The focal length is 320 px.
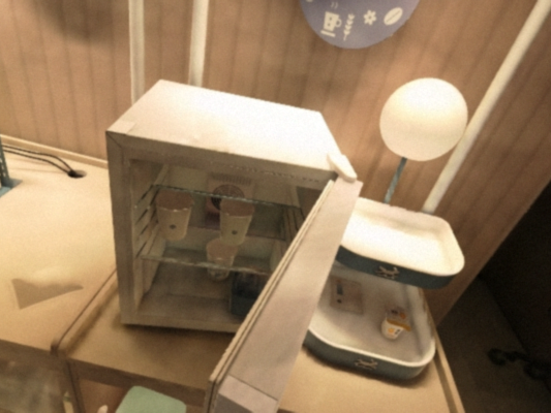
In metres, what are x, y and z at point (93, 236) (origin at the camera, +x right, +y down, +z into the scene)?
(-0.510, 0.086, 0.915)

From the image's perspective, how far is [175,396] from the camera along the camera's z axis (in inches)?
27.78

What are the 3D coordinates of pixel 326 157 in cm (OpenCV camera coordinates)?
(8.7, -8.4, 54.8)

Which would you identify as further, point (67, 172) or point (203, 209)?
point (67, 172)

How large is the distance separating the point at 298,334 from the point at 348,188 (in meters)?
0.272

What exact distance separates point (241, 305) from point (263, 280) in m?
0.072

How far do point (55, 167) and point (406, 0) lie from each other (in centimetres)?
119.2

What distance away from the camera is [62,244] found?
87.0 centimetres

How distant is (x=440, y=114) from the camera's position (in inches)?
27.45

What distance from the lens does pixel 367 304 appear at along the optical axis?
91.6cm

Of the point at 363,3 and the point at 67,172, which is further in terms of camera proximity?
the point at 67,172

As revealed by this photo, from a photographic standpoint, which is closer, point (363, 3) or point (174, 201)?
point (174, 201)

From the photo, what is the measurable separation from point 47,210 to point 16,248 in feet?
0.551

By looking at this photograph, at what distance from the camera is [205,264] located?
632mm

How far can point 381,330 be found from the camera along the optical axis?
0.843 meters

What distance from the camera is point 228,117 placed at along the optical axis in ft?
2.024

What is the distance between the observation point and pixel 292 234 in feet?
2.278

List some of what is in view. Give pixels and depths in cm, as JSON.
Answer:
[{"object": "mini fridge", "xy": [238, 144], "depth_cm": 52.3}, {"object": "yogurt cup", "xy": [398, 323], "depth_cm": 79.9}]
